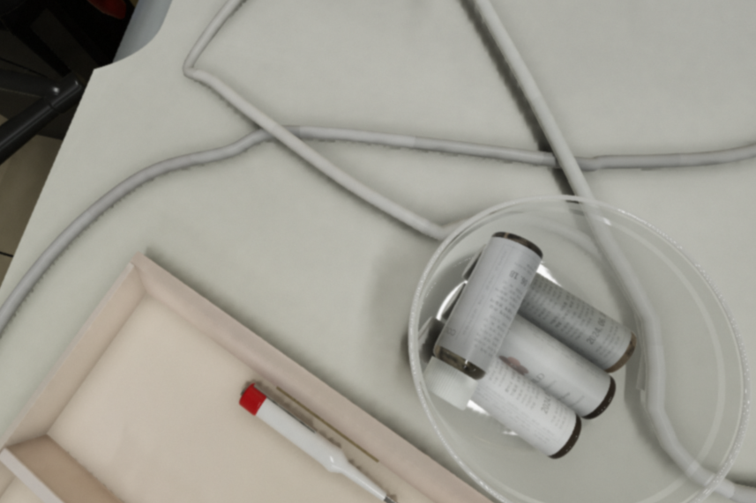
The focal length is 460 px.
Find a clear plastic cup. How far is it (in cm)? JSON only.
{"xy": [654, 455], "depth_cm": 17.4}
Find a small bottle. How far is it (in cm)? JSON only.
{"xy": [572, 319], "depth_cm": 21.1}
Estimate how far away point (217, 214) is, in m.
0.271
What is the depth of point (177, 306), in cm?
24.7
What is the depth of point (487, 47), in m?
0.280
